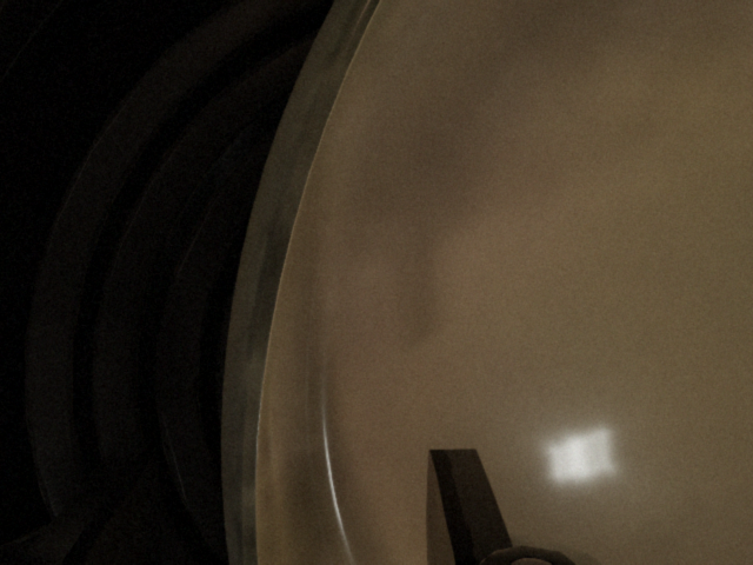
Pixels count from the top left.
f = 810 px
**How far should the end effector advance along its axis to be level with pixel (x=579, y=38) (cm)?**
Approx. 4.9 cm.

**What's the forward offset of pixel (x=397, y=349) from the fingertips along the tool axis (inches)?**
Pixel (x=397, y=349): 1.4 in.

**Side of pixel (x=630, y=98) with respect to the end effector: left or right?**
I'd say right.

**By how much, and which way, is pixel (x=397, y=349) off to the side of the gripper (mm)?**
Roughly 18 mm right.

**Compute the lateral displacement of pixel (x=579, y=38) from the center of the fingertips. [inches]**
From here, 2.2 in right.

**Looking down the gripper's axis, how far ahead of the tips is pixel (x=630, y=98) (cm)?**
About 5.4 cm along the axis.

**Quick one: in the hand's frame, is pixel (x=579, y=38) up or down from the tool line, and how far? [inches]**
Go 3.1 in up.

